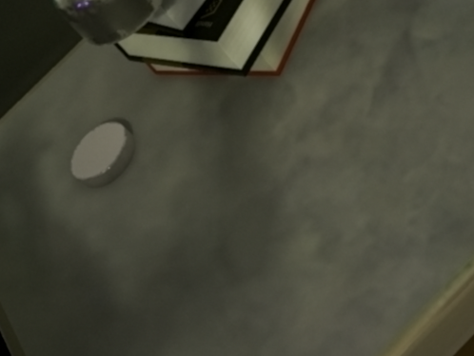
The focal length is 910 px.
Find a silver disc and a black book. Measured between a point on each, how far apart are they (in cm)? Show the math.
Silver disc: pixel (99, 170), depth ≈ 80.3 cm
Black book: pixel (239, 9), depth ≈ 72.6 cm
Difference across the image ≈ 18.3 cm
Depth difference = 80.3 − 72.6 = 7.7 cm
Distance = √(difference across the image² + depth difference²) = √(18.3² + 7.7²) = 19.9 cm
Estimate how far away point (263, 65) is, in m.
0.77
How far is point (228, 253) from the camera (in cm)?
67.9
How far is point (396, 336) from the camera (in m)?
0.56
